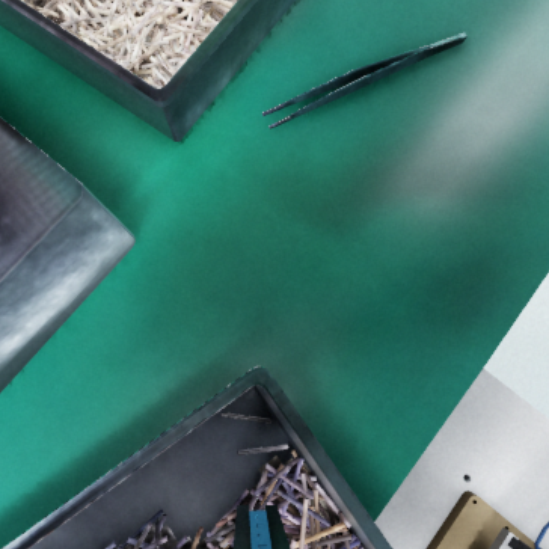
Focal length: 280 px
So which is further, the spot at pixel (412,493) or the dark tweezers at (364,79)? The spot at pixel (412,493)
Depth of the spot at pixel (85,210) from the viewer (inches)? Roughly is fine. 4 inches
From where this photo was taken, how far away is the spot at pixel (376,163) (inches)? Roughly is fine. 7 inches
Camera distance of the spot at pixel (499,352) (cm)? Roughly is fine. 98 centimeters
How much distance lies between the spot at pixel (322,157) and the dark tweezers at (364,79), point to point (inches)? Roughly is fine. 2 inches
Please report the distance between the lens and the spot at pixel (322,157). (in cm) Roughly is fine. 18 centimeters
